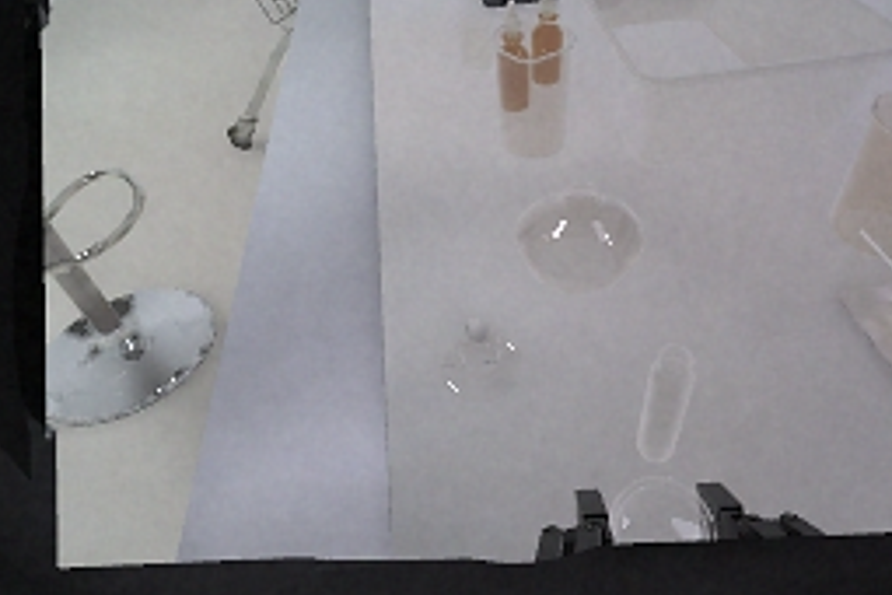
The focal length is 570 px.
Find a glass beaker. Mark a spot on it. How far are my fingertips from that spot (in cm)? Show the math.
Where the fingertips would meet: at (651, 515), depth: about 19.0 cm
Glass beaker: at (540, 103), depth: about 47.6 cm
Forward = object depth - fingertip depth = 47.6 - 19.0 = 28.6 cm
Right of the fingertips: about -2.7 cm
Down from the fingertips: about -20.0 cm
Straight-line distance = sqrt(forward^2 + right^2 + down^2) = sqrt(28.6^2 + (-2.7)^2 + (-20.0)^2) = 35.0 cm
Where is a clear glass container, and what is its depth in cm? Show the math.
Position in the image: (599, 250)
Edges: (538, 280), (619, 199)
Apparent size = sqrt((619 - 538)^2 + (280 - 199)^2) = 115 px
True size: about 7.9 cm
Distance from the camera = focal length * true size / apparent size = 570 * 7.9 / 115 = 39.2 cm
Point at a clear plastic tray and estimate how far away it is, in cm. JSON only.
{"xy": [666, 22], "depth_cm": 74.4}
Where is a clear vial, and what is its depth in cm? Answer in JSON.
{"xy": [662, 432], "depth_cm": 27.9}
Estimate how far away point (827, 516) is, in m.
0.280
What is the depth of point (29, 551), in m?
0.015
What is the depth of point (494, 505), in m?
0.287
